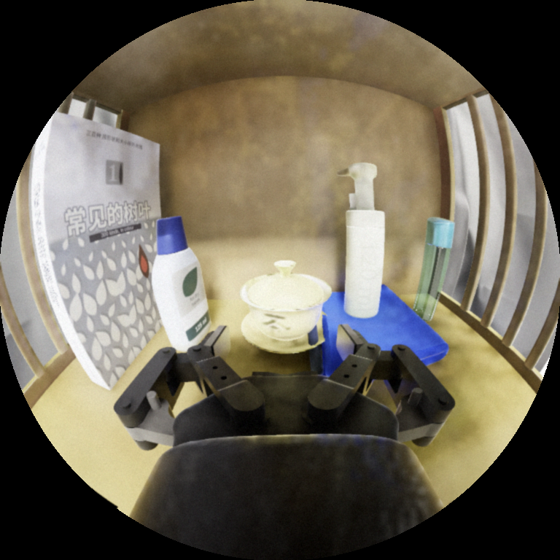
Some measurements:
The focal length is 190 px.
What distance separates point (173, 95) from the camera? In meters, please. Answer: 0.175 m
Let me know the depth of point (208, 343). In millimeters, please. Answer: 110 mm
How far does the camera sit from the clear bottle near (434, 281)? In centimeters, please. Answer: 18.9 cm
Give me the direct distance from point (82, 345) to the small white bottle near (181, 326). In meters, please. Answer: 0.101 m
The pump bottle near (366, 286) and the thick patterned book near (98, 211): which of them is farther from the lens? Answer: the pump bottle
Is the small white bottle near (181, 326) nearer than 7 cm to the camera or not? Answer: no
